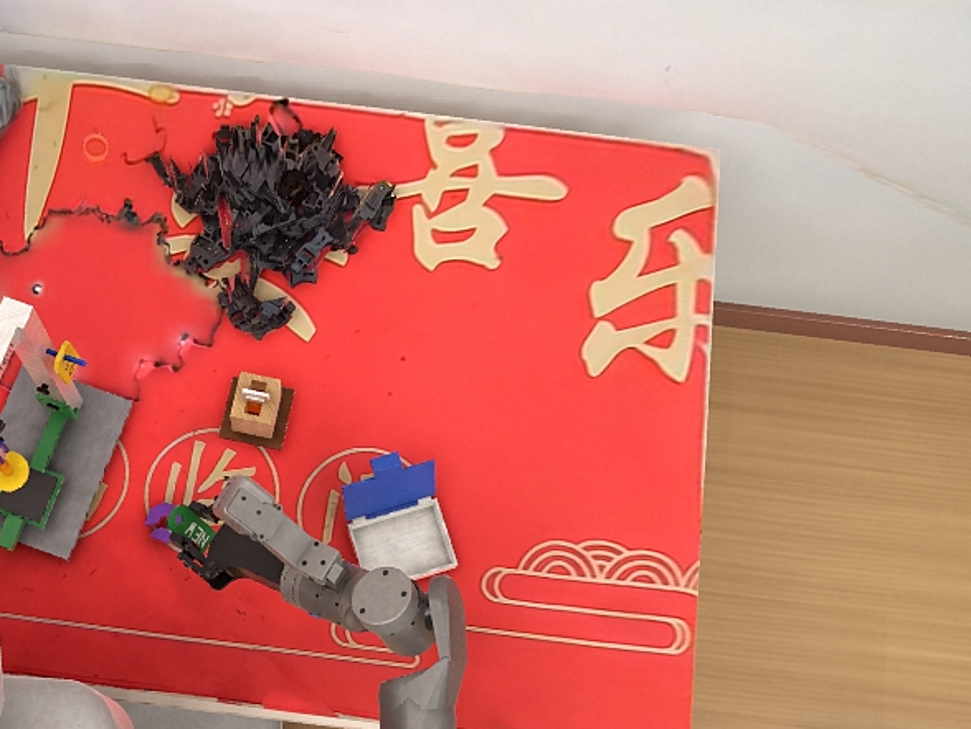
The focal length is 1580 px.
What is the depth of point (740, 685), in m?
2.453
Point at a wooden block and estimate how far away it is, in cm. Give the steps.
Position in the image: (274, 432)
Opposite edges: (226, 403), (288, 417)
Apparent size = sqrt((288 - 226)^2 + (417 - 403)^2) = 64 px
Actual size: about 7.1 cm
Distance from the camera = focal length * actual size / apparent size = 1580 * 7.1 / 64 = 175.3 cm
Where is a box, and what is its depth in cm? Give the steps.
Position in the image: (383, 541)
Opposite edges: (347, 529), (438, 508)
Apparent size = sqrt((438 - 347)^2 + (529 - 508)^2) = 93 px
Actual size: about 10.4 cm
Distance from the camera = focal length * actual size / apparent size = 1580 * 10.4 / 93 = 176.7 cm
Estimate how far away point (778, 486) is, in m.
2.549
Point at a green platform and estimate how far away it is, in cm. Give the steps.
Position in the image: (10, 503)
Opposite edges: (5, 548), (63, 403)
Apparent size = sqrt((63 - 5)^2 + (548 - 403)^2) = 156 px
Actual size: about 16.5 cm
Distance from the camera = focal length * actual size / apparent size = 1580 * 16.5 / 156 = 167.1 cm
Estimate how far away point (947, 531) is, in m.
2.534
